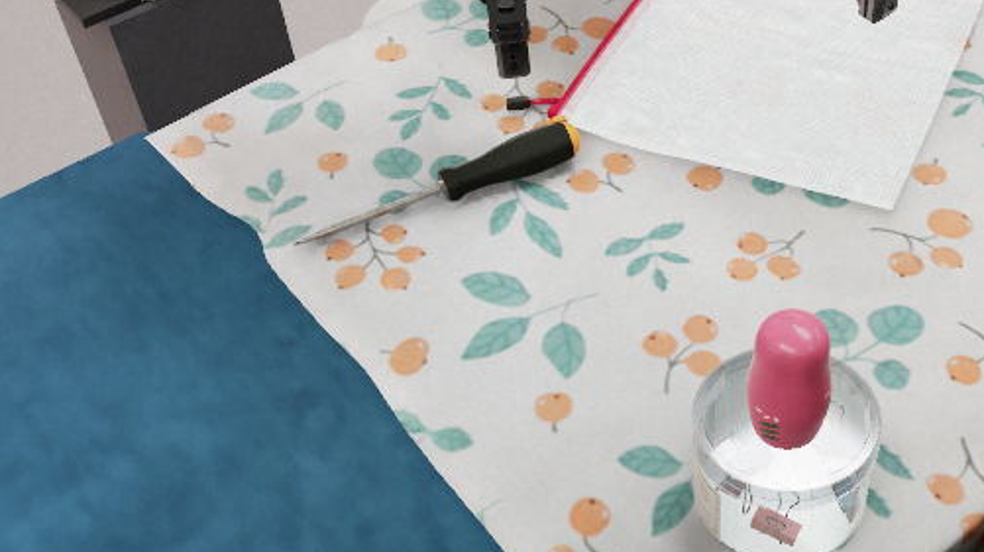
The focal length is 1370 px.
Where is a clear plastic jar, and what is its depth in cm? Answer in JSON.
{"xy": [786, 547], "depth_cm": 70.3}
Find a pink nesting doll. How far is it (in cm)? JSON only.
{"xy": [802, 370], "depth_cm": 63.5}
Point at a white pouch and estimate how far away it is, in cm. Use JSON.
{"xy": [794, 109], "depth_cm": 96.7}
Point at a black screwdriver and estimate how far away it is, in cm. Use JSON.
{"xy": [527, 156], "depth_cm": 90.7}
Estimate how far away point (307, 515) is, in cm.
74.9
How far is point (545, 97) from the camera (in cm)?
98.7
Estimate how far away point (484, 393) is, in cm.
80.1
